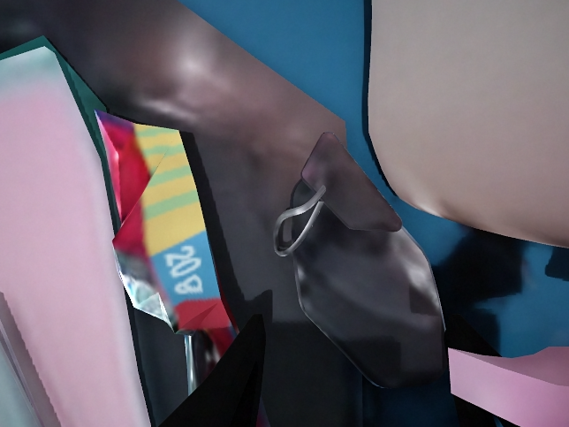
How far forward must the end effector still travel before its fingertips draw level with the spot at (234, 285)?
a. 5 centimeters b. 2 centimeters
b
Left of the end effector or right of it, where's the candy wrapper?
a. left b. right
a
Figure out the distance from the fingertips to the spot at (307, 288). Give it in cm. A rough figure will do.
2 centimeters.
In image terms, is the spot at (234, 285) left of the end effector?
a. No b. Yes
b
